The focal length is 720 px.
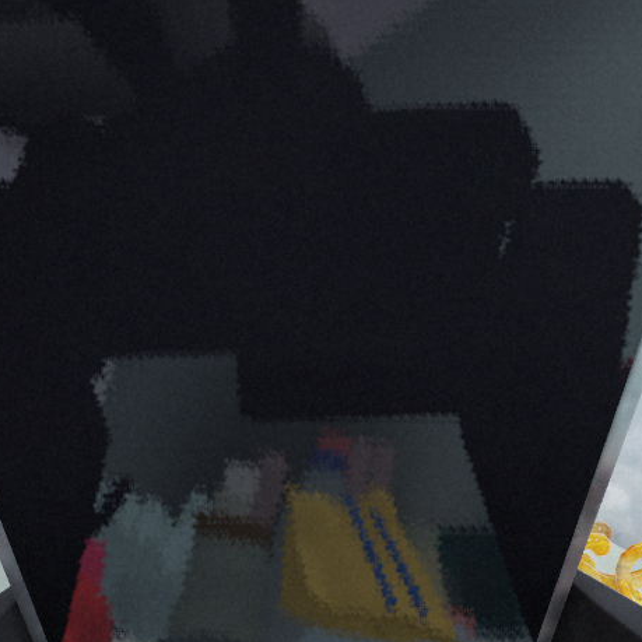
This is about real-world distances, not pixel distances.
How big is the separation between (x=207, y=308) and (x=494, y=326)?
2.9 cm

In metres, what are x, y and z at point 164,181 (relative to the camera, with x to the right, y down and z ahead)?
(-0.014, -0.012, 0.064)

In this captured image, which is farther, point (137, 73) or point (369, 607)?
point (369, 607)

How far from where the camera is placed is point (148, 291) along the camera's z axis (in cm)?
7.0

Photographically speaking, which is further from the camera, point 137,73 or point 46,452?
point 46,452

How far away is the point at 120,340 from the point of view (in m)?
0.073

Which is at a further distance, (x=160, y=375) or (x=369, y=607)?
(x=369, y=607)

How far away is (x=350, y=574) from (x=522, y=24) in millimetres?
69

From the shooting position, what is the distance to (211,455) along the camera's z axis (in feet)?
0.270

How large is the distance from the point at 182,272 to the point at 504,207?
30 millimetres

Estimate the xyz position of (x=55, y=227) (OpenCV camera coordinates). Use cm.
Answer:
(-2.5, -0.9, 6.5)

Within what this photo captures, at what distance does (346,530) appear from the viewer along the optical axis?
9.1 centimetres

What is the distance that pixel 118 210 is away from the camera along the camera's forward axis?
0.212 feet

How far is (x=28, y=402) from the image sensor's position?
0.250ft

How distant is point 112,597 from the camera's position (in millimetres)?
96

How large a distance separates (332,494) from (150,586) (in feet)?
0.098

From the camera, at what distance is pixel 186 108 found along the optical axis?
60 millimetres

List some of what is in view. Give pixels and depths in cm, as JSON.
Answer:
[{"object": "black phone", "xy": [164, 319], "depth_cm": 7.2}]
